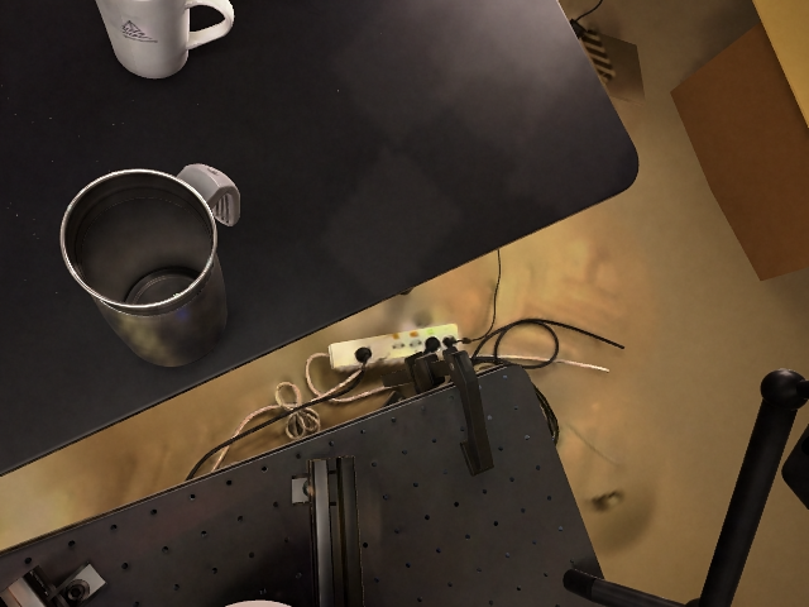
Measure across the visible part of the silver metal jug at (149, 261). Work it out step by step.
Actual size ≈ 9.9 cm
Opposite edges: (60, 250), (220, 270)
Apparent size = √((220 - 60)² + (270 - 250)²) = 161 px
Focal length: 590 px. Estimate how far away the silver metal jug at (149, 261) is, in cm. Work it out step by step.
Depth = focal length · actual size / apparent size = 590 · 9.9 / 161 = 36.3 cm
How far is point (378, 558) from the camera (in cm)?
52.2
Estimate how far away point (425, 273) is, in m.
0.636
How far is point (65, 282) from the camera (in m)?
0.535
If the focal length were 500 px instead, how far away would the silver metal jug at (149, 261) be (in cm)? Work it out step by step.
Depth = focal length · actual size / apparent size = 500 · 9.9 / 161 = 30.7 cm
